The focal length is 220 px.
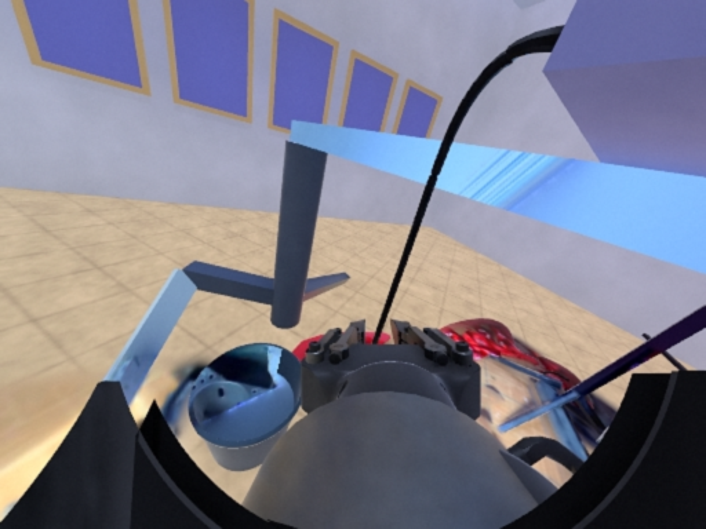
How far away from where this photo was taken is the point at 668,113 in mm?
61

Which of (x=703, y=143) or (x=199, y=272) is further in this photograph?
(x=199, y=272)

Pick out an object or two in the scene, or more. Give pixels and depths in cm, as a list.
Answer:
- black cord [486, 76]: 10.3 cm

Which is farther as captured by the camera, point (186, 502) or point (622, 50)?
point (622, 50)

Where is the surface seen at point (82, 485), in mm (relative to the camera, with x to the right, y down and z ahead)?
(-13, 11, 10)

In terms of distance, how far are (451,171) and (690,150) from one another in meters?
0.132

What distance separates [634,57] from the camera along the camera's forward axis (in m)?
0.045

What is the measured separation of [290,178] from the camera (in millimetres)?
508

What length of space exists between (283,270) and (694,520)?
64.3 centimetres

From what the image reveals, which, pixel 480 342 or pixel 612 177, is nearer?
pixel 612 177

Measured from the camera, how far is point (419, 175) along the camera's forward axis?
0.228 metres

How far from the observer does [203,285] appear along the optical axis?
649 mm

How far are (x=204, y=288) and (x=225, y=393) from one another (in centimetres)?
33.9

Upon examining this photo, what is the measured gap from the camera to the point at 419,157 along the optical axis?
8.92 inches

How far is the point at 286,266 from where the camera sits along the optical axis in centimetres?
61.0

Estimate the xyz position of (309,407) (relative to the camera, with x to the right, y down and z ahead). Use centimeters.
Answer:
(-2.2, 7.1, 10.9)

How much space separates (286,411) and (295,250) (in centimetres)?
51.1

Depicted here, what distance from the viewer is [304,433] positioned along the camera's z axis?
4.1 cm
